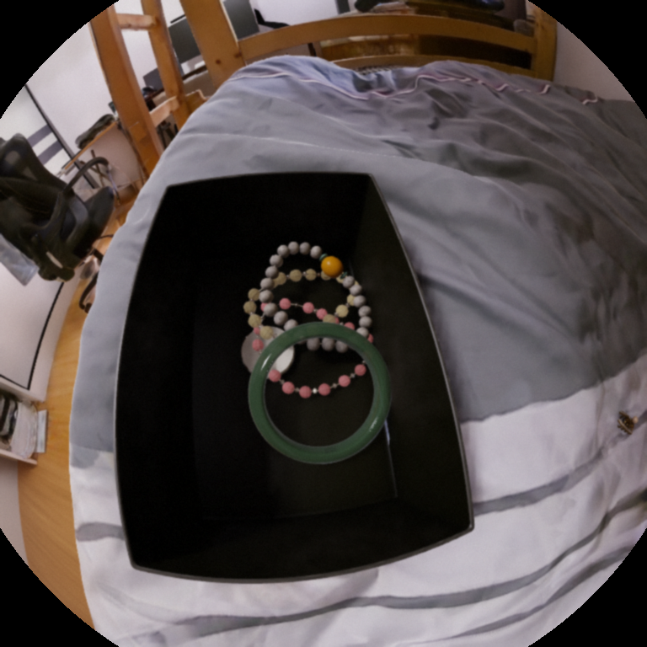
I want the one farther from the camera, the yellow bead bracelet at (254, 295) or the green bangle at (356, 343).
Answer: yellow bead bracelet
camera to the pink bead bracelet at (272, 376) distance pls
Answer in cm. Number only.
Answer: 13.8
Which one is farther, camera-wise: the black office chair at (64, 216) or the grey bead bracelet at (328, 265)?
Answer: black office chair
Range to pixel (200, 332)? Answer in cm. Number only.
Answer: 15.5
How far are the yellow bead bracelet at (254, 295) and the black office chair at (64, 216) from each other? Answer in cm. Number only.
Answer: 127.6
